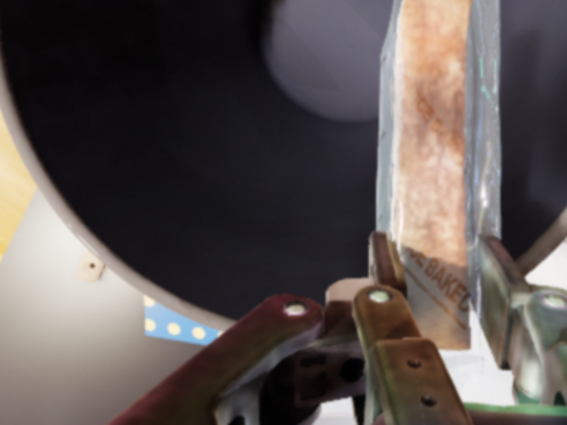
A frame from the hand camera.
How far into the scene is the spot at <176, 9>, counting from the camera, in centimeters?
Approx. 37.3 cm
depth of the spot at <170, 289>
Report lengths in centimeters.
Approx. 28.7 cm
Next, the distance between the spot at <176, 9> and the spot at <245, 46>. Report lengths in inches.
Approx. 4.1 in
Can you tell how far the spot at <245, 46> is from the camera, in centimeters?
Approx. 46.8 cm
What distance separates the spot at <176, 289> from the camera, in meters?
Approx. 0.289 m
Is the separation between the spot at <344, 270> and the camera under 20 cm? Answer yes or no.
No
